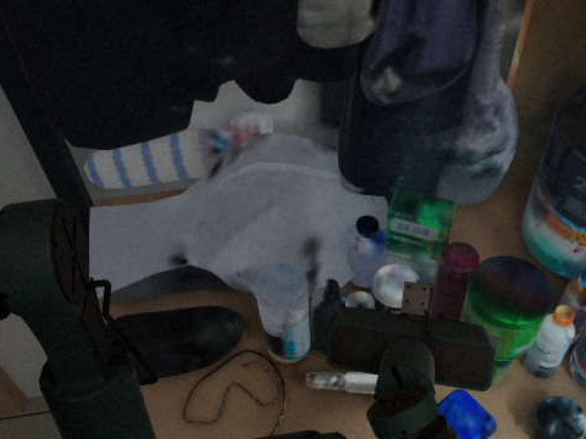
The z-distance from the camera to the spot at pixel (480,154) is 90 cm.
Between the large black tub at (573,221) and the spot at pixel (521,314), the nearer to the camera turns out to be the spot at pixel (521,314).
Checking the spot at pixel (50,248) against the spot at pixel (426,206), the one with less depth is the spot at pixel (50,248).
From the large black tub at (573,221) to the spot at pixel (581,168) it is 9 cm.
The distance between the lens and the spot at pixel (581,168) is 79 cm.
The z-distance from the camera to the spot at pixel (490,112) is 85 cm.
